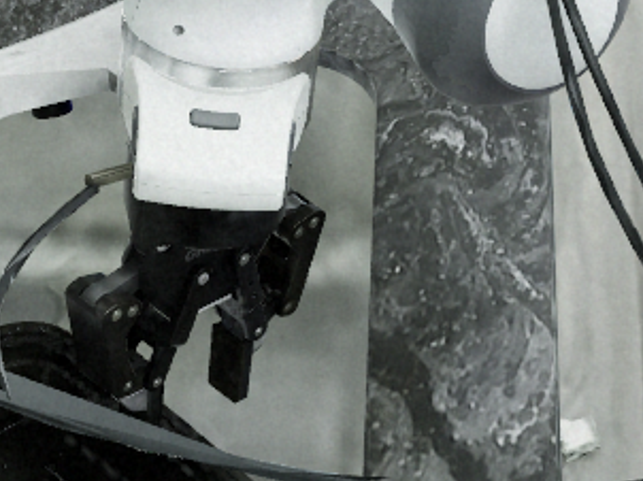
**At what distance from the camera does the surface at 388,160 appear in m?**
1.34 meters

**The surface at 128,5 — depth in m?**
1.20 meters

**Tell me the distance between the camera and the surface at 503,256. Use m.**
1.29 meters

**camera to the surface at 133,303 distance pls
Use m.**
1.25 meters

